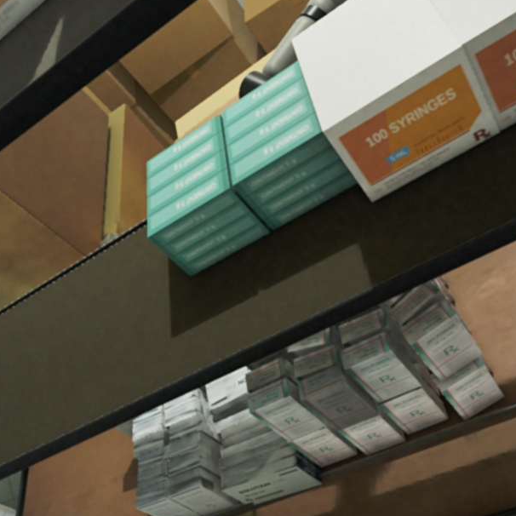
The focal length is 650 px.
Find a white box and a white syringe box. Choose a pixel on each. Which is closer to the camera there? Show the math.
White box: at (258, 478), depth ≈ 101.0 cm
White syringe box: at (396, 49), depth ≈ 66.7 cm
Compare the depths: 66.7 < 101.0
Closer to the camera: white syringe box
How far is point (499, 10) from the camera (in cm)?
60.5
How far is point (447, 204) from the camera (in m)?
0.68
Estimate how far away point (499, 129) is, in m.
0.69
